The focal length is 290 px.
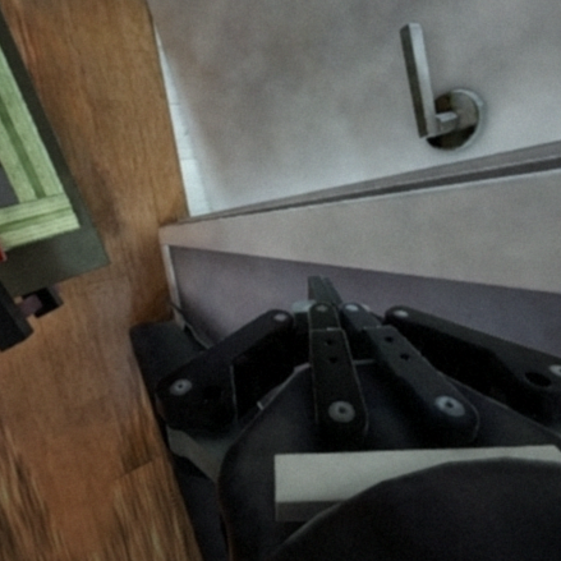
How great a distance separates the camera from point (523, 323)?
18.8 cm

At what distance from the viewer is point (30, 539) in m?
1.00

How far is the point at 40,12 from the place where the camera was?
0.77 metres

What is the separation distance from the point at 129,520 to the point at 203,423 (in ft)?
4.80

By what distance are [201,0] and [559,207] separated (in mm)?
907

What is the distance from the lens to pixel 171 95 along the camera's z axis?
99.9cm

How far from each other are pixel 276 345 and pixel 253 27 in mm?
702

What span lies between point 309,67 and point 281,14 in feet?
0.38

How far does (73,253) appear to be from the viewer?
1.096 ft

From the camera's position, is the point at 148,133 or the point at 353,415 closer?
the point at 353,415

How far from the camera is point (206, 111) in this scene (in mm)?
860

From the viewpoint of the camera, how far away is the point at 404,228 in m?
0.21

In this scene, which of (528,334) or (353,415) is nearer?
(353,415)

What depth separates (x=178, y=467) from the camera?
0.09 meters

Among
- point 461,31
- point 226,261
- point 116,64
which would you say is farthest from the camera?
point 116,64

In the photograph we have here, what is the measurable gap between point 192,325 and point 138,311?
0.42m

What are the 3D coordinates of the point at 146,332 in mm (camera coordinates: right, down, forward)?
(-436, 154, 948)

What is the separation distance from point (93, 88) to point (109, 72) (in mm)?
80

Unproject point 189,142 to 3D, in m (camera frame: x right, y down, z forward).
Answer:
(-0.356, -0.540, 1.060)

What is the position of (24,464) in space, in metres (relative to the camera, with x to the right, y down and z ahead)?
(-0.804, 0.558, 0.959)

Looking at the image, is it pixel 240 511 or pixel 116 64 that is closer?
pixel 240 511

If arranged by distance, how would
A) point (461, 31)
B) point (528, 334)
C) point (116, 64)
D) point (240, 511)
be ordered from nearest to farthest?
point (240, 511), point (528, 334), point (461, 31), point (116, 64)

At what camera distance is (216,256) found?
61.3cm
